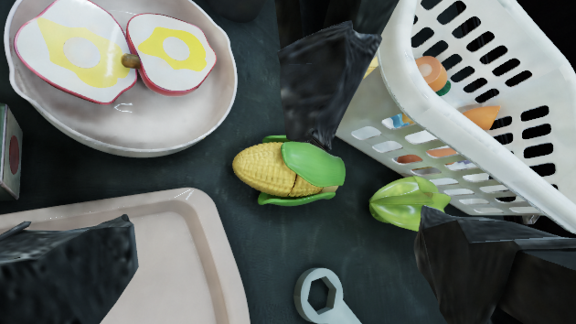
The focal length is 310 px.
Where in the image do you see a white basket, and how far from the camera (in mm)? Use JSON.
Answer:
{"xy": [372, 114], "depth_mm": 229}

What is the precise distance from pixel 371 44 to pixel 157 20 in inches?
6.95

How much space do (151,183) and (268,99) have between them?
4.49 inches

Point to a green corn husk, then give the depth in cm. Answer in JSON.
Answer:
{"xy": [325, 167], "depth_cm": 21.9}

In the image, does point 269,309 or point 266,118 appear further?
point 266,118

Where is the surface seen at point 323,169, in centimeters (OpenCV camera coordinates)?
(2.5, 0.6, 21.7)

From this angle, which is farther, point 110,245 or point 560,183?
point 560,183

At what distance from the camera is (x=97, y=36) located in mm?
184

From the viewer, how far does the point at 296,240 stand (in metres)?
0.240

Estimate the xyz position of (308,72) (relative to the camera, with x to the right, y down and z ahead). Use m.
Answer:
(0.005, -0.021, 0.076)

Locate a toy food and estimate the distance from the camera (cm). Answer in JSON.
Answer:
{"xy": [160, 42], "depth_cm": 20.1}

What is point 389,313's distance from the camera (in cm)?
26.5

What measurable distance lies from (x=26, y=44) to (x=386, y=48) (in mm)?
189

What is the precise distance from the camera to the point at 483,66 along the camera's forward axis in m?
0.351

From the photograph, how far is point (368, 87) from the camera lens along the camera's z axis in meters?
0.222

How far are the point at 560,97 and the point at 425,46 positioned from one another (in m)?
0.162

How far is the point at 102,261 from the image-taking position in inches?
2.43

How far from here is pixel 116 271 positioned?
0.065m

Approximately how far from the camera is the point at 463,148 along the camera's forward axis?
0.662ft

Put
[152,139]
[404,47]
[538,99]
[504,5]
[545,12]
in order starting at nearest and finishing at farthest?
[404,47], [152,139], [504,5], [538,99], [545,12]
